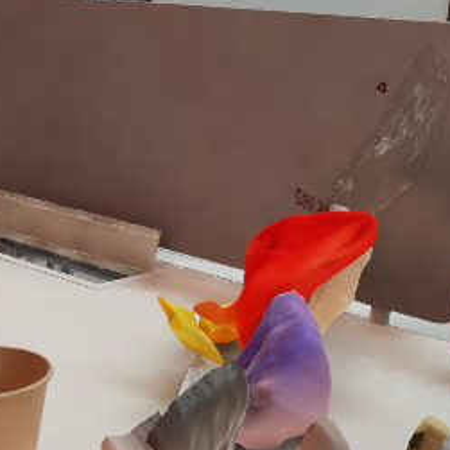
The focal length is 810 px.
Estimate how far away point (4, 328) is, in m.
0.795
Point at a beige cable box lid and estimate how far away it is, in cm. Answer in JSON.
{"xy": [81, 232], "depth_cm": 111.2}
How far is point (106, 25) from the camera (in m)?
1.092
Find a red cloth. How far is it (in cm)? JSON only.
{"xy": [320, 250], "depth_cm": 71.8}
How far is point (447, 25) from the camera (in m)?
0.836
